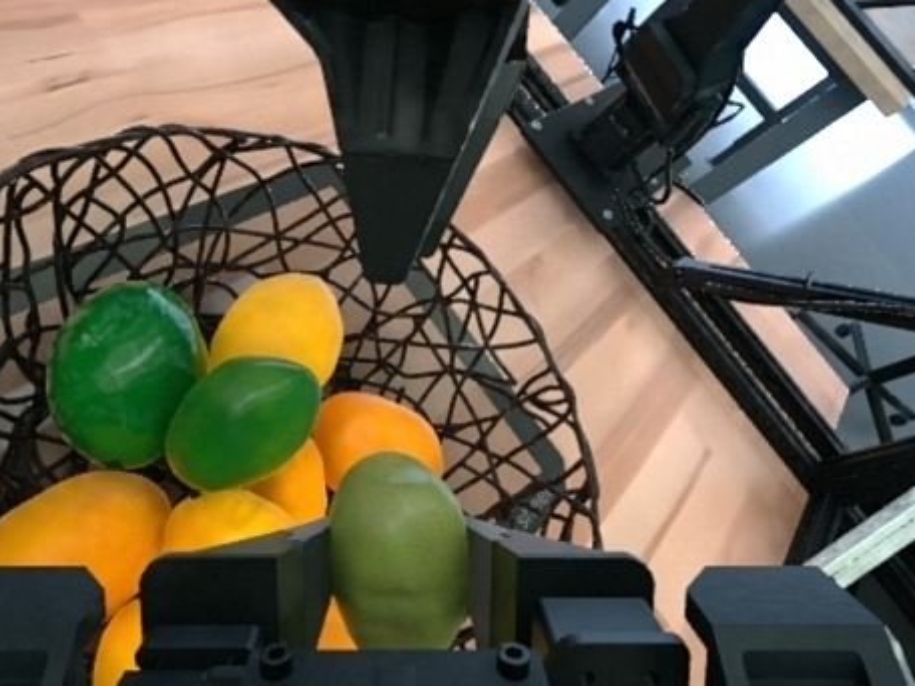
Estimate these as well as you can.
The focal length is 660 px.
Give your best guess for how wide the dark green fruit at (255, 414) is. roughly 0.066 m
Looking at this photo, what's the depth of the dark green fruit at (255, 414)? roughly 0.261 m
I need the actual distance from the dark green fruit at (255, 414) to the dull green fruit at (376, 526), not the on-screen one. roughly 0.099 m
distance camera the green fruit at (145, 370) roughly 0.280 m
